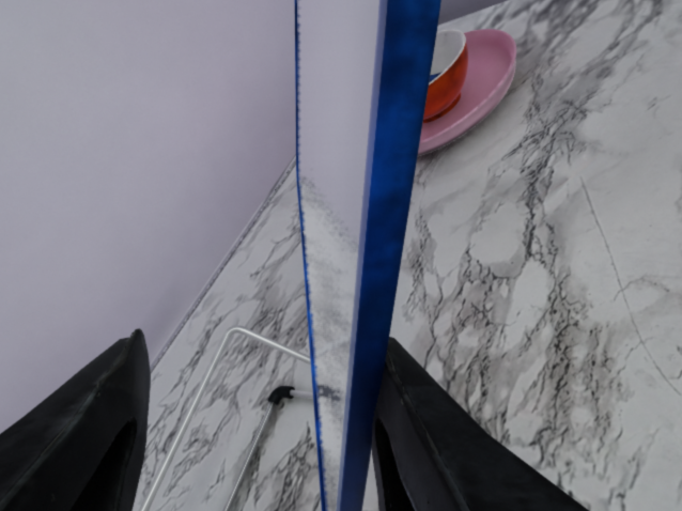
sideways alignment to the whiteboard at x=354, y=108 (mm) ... right: 16
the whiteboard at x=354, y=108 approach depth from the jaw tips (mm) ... 11
